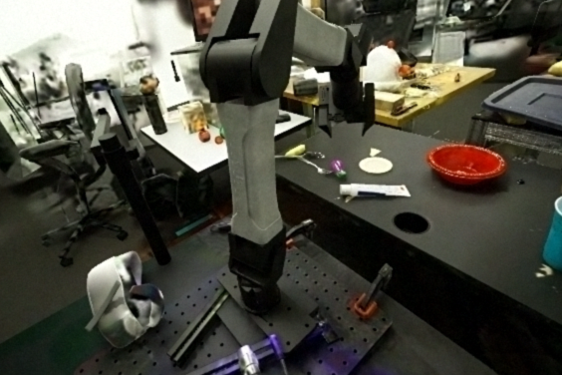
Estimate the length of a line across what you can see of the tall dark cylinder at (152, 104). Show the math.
True span ~ 32.9 cm
Edge pixels: (147, 73), (157, 134)
Span in the image = sqrt((157 - 147)**2 + (134 - 73)**2) = 62 px
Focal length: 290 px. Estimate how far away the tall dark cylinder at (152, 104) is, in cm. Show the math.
Distance from the camera = focal length * true span / span in the image = 290 * 32.9 / 62 = 153.9 cm
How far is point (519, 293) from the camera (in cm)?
50.4
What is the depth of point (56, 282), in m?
1.73
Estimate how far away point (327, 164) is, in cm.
96.0
